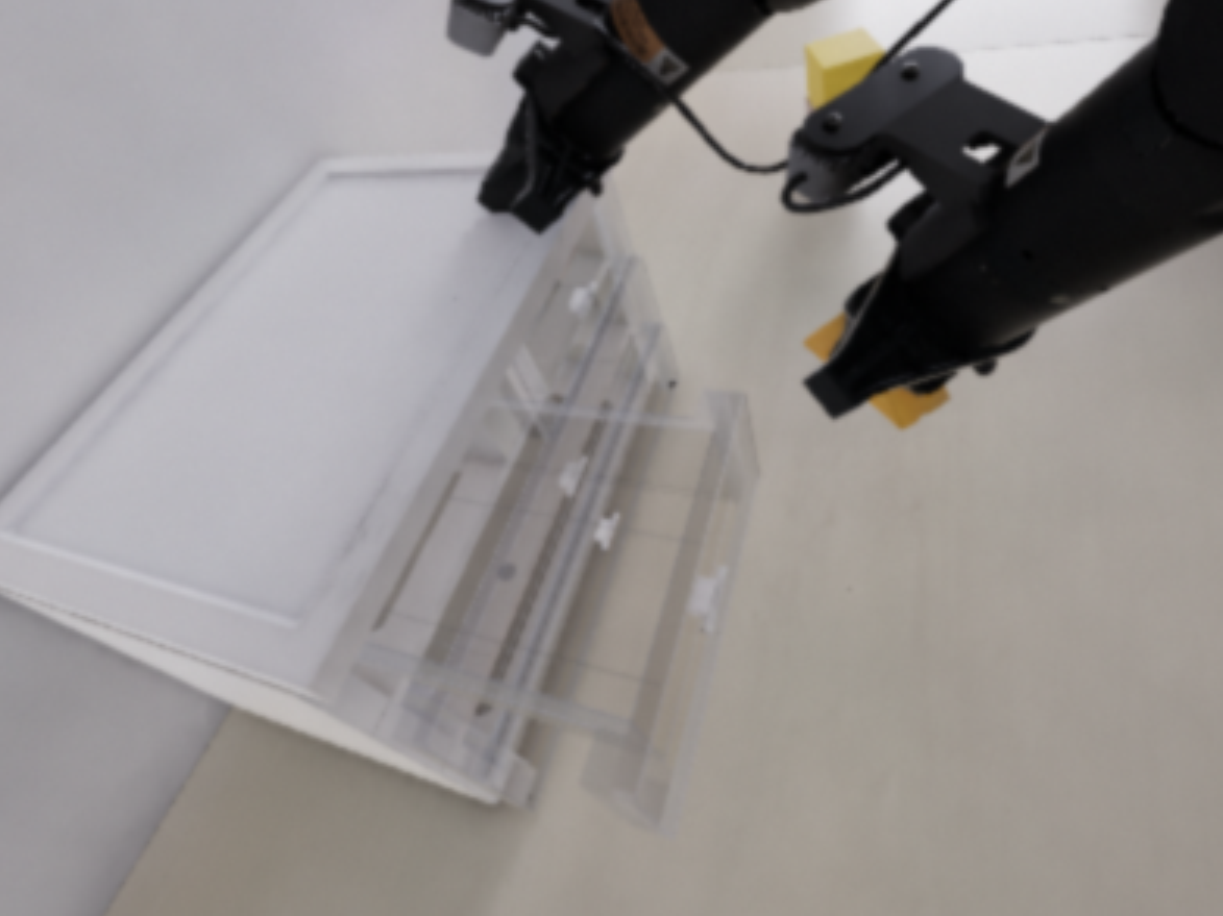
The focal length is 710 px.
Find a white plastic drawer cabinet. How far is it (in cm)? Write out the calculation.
Pixel: (373, 392)
Edge pixels: (299, 731), (497, 213)
Apparent span = √((497 - 299)² + (731 - 213)²) = 555 px
True span ≈ 29.9 cm
Depth = focal length · true span / apparent span = 710 · 29.9 / 555 = 38.3 cm
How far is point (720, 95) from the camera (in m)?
0.929
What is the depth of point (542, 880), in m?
0.406
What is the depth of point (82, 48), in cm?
40.0
